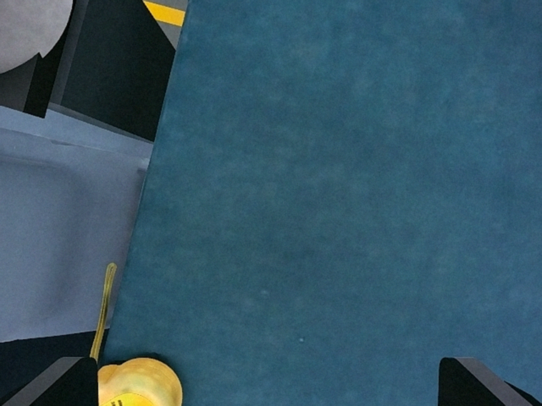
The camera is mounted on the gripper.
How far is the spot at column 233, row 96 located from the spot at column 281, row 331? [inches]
8.2
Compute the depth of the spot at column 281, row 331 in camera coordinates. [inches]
11.2
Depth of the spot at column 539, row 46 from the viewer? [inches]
10.8
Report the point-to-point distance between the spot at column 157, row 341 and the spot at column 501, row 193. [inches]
13.0
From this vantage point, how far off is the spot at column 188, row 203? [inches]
10.9
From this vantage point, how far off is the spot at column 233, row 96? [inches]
10.8
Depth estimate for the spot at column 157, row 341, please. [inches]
11.1
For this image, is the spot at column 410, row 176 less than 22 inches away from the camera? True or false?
True
